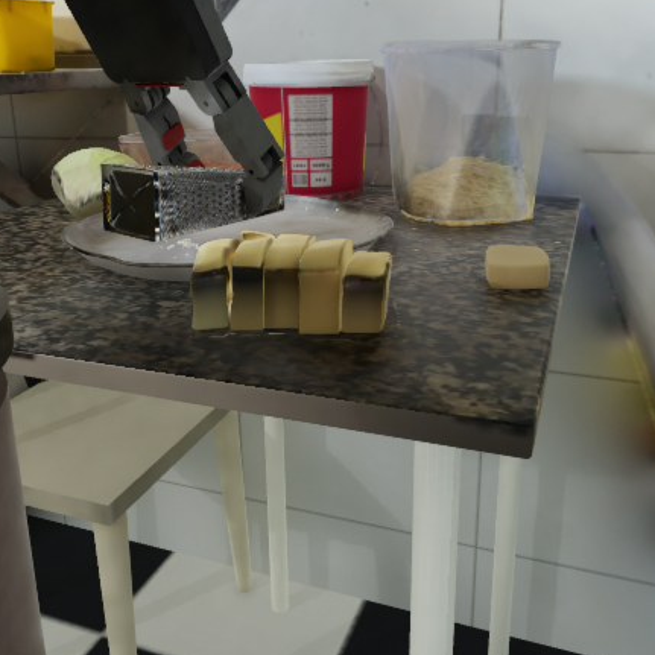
Prompt: How far back from the lens is the silver metal box grater at pixel (x=155, y=201), in centimetres? Return JSON.
Response: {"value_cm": 65}

Prompt: How far back from the lens is the spot at pixel (x=240, y=184), in centimetres? Return JSON.
Response: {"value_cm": 73}

Prompt: How far back from the lens is the tall clear plastic container at pixel (x=456, y=93), in centimetres? Return JSON.
Response: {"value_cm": 77}

